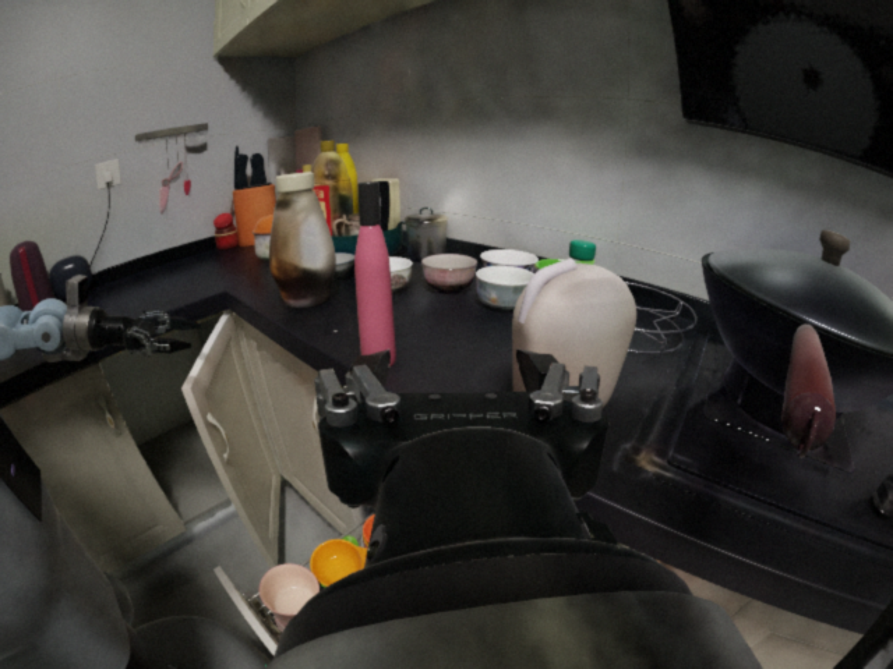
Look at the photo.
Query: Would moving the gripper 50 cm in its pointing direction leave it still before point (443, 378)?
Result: Nope.
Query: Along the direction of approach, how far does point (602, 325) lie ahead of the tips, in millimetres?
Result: 129 mm.
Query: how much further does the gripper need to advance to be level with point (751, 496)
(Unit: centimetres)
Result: 1.0 cm.
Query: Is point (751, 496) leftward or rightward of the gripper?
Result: Right.
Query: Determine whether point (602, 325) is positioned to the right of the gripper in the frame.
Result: Yep.
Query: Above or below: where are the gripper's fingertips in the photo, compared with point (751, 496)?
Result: Above.
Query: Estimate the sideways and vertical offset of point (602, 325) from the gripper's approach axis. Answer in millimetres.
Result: Right by 151 mm; down by 14 mm.
